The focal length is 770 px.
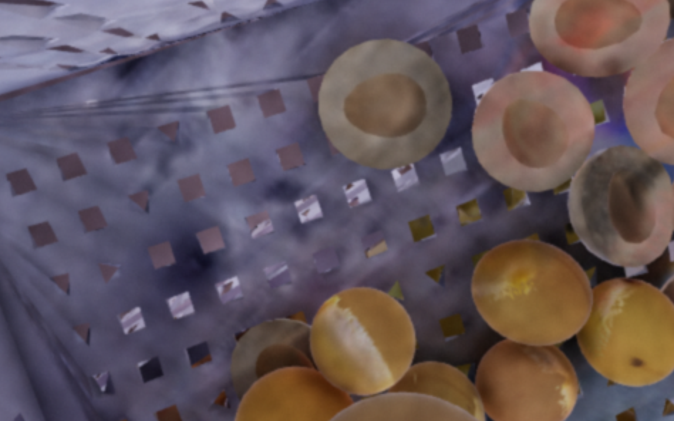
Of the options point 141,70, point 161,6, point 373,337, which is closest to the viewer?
point 161,6

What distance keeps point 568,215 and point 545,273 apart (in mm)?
42

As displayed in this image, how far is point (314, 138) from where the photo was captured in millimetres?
295

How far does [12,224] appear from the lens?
0.298 m

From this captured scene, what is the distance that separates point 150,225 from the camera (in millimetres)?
299

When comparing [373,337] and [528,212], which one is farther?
[528,212]

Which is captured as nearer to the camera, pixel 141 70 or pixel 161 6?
pixel 161 6

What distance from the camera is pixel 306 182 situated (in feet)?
0.979

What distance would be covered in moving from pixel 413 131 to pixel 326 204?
4.7 centimetres

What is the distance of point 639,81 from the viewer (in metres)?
0.277

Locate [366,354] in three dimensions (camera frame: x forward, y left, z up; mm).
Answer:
(259, -10, -48)

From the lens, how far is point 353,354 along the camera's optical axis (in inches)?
10.18

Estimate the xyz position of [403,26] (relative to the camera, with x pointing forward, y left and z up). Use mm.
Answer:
(288, -25, 70)

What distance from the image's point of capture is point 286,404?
26.2cm

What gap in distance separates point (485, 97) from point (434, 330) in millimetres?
98

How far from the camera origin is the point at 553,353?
0.289 m

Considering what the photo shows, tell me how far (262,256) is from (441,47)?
0.107 metres
